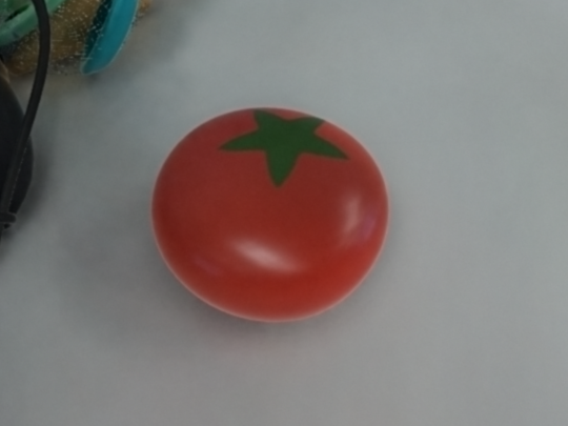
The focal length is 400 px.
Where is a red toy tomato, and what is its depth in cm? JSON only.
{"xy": [304, 238], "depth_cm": 7.7}
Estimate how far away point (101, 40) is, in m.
0.153
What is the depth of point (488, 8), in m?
0.252
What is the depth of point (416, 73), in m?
0.191
